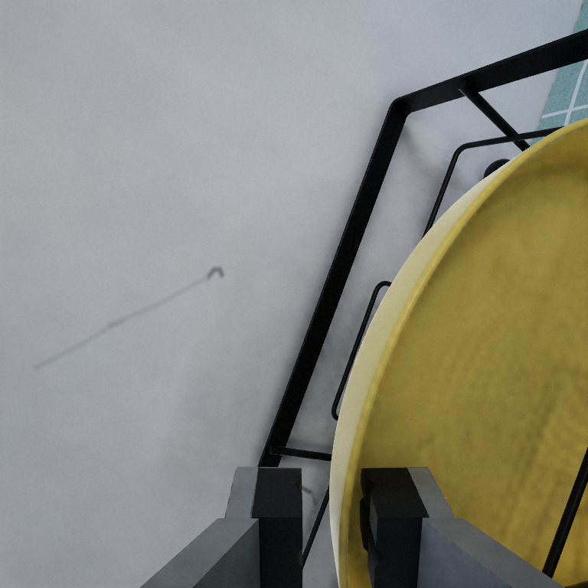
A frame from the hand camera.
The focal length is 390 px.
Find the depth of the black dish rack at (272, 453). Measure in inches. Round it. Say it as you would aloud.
Nine inches.
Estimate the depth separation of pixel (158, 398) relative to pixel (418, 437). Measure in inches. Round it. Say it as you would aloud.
Three inches.
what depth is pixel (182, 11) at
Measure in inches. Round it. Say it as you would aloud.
Seven inches.
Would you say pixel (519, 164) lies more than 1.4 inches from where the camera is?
Yes.
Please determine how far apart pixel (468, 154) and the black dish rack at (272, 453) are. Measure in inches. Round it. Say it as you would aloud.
Nine inches.
